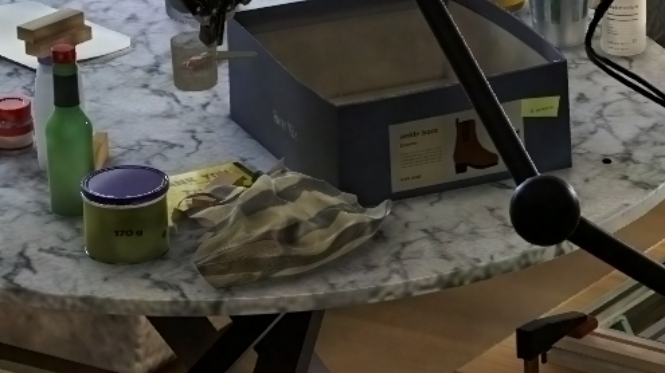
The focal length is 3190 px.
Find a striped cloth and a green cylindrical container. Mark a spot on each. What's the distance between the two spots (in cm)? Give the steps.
Striped cloth: at (266, 246), depth ~ 306.6 cm
Green cylindrical container: at (151, 236), depth ~ 313.6 cm
Offset in the image plane ~ 11.7 cm
Depth offset = 313.6 - 306.6 = 7.0 cm
Distance = sqrt(offset in the image plane**2 + depth offset**2) = sqrt(11.7**2 + 7.0**2) = 13.6 cm
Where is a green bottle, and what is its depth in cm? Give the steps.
Pixel: (66, 142)
Edges: (63, 64), (75, 217)
Size in the image = sqrt((75 - 63)**2 + (217 - 64)**2) = 153 px
Physical size ~ 16.1 cm
Depth = focal length * physical size / size in the image = 3190 * 16.1 / 153 = 335.7 cm
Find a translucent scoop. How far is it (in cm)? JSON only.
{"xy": [190, 52], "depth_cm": 312.2}
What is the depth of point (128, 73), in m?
3.657
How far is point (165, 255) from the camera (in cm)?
315.8
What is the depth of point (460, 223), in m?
3.226
